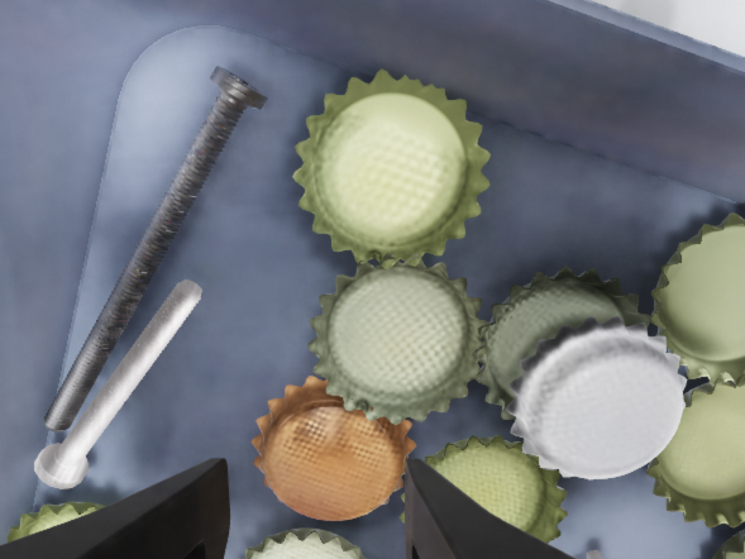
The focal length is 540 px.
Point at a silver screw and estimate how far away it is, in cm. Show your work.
Pixel: (49, 466)
Edges: (46, 484), (200, 294)
Size in the image = sqrt((200 - 46)^2 + (484 - 294)^2) = 245 px
True size: about 4.5 cm
Depth = focal length * true size / size in the image = 540 * 4.5 / 245 = 9.9 cm
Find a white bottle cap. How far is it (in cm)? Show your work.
Pixel: (602, 419)
Edges: (515, 397), (682, 397)
Size in the image = 682 - 515 = 167 px
True size: about 2.8 cm
Depth = focal length * true size / size in the image = 540 * 2.8 / 167 = 9.1 cm
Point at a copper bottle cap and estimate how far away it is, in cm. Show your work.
Pixel: (306, 466)
Edges: (257, 418), (398, 489)
Size in the image = sqrt((398 - 257)^2 + (489 - 418)^2) = 158 px
True size: about 3.1 cm
Depth = focal length * true size / size in the image = 540 * 3.1 / 158 = 10.6 cm
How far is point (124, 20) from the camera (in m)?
0.081
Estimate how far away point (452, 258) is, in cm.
9.9
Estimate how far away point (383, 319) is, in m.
0.101
